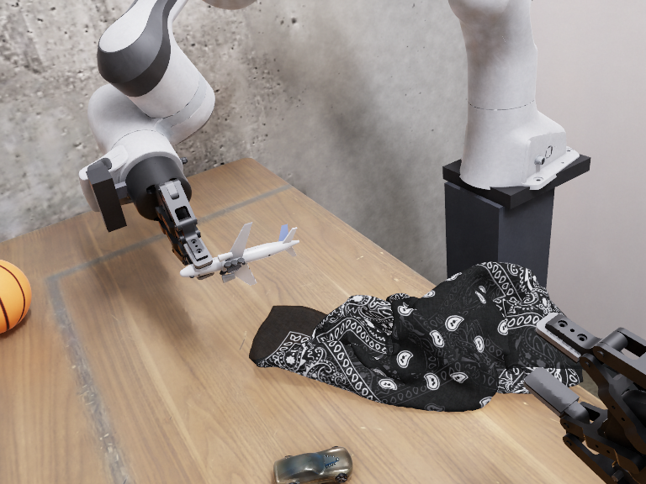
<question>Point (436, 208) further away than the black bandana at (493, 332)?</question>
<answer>Yes.</answer>
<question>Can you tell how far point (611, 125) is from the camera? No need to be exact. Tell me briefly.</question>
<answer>Its depth is about 1.36m.</answer>
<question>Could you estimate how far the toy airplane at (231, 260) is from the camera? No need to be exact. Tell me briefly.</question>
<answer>0.67m.</answer>
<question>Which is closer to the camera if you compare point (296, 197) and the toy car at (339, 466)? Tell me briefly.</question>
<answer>The toy car at (339, 466) is nearer.</answer>
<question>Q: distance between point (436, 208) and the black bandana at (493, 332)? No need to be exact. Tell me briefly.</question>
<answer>Around 1.11m.</answer>
